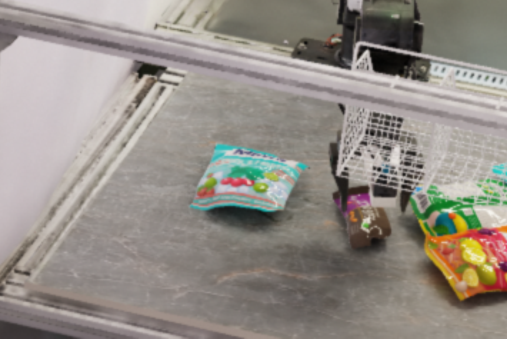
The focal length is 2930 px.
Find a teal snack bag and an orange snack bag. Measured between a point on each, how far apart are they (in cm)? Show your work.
Teal snack bag: pixel (236, 173), depth ≈ 392.8 cm
Orange snack bag: pixel (500, 256), depth ≈ 378.7 cm
Difference across the image ≈ 35.5 cm
Depth difference = 392.8 − 378.7 = 14.1 cm
Straight-line distance = √(difference across the image² + depth difference²) = √(35.5² + 14.1²) = 38.2 cm
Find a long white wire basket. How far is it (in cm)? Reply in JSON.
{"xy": [442, 158], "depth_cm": 343.9}
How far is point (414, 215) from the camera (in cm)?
393.4
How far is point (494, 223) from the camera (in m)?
3.880
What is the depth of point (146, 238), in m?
3.832
